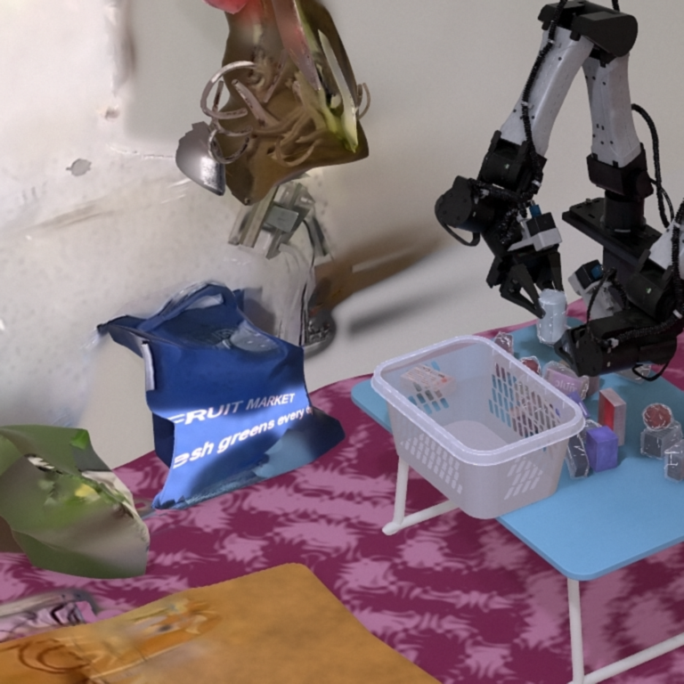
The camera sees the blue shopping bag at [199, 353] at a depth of 11.7 feet.
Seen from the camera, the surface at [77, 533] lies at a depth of 10.8 feet.
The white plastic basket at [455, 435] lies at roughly 10.8 feet from the camera.
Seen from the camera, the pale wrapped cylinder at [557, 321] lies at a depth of 10.5 feet.
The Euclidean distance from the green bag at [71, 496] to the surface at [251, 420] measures 1.6 feet.
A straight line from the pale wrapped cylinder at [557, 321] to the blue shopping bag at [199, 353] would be 2.1 feet long.
